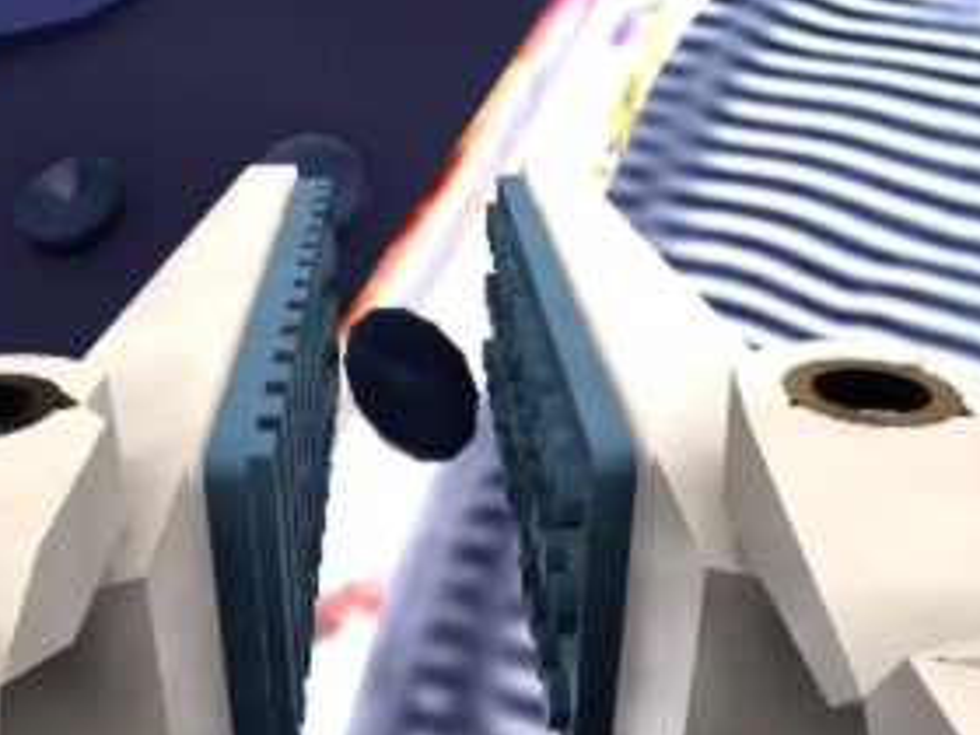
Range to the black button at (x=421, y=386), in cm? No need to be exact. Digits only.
10
